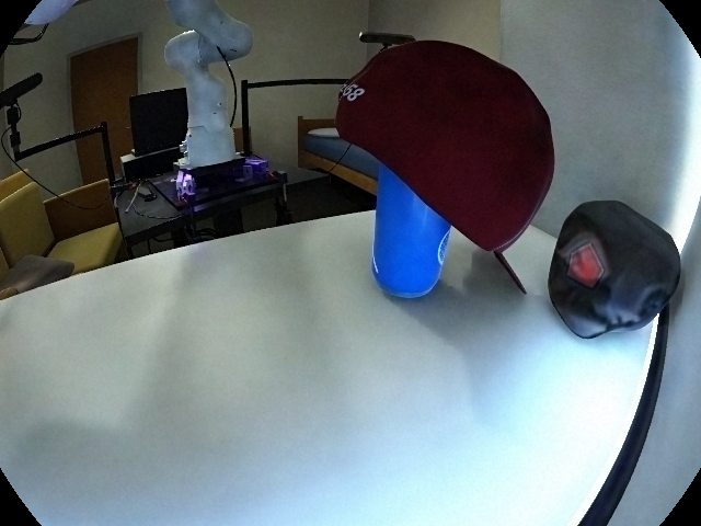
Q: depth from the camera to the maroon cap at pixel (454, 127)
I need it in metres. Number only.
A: 0.143
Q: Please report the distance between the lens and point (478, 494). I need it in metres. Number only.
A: 0.106
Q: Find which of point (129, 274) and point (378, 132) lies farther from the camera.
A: point (129, 274)
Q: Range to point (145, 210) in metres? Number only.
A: 0.552
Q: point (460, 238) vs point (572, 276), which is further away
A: point (460, 238)
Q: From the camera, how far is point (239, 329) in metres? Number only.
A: 0.215
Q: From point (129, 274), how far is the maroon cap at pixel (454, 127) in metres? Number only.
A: 0.366
